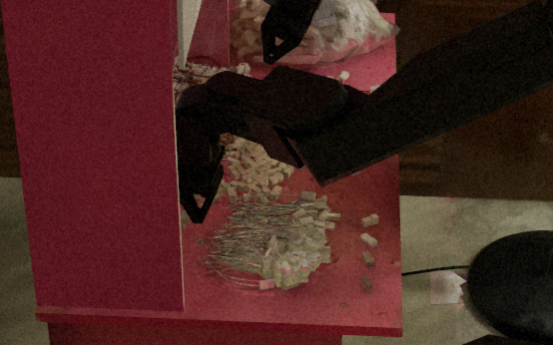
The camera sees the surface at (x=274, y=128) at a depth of 5 ft.
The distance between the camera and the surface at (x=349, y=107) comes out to 5 ft.
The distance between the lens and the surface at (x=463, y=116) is 5 ft.
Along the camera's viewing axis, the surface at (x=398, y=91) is 5 ft out.
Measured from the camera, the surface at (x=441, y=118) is 5 ft away.
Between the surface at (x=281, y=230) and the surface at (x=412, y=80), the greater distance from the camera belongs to the surface at (x=281, y=230).
